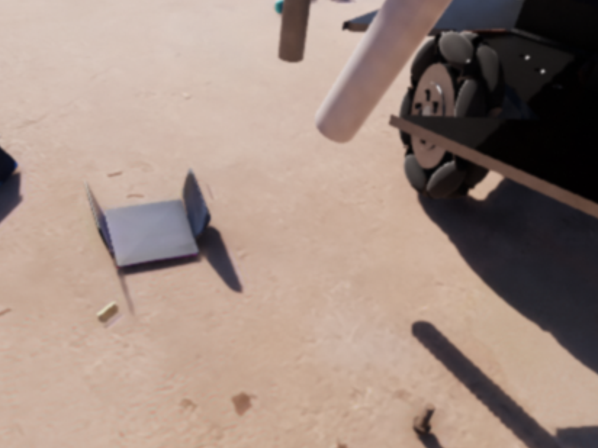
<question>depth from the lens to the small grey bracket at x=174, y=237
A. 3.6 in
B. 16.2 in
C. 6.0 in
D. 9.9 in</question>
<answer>B</answer>
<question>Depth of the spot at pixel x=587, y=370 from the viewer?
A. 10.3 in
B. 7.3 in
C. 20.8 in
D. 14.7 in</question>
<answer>D</answer>
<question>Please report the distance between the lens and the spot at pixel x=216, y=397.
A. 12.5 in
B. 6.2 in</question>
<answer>A</answer>
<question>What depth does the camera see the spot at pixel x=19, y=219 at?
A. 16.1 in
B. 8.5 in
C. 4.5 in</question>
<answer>A</answer>
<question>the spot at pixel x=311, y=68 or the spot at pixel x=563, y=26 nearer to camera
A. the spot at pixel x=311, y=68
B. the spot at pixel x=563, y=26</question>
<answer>B</answer>
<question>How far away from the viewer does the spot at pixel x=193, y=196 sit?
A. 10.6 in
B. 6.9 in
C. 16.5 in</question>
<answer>C</answer>
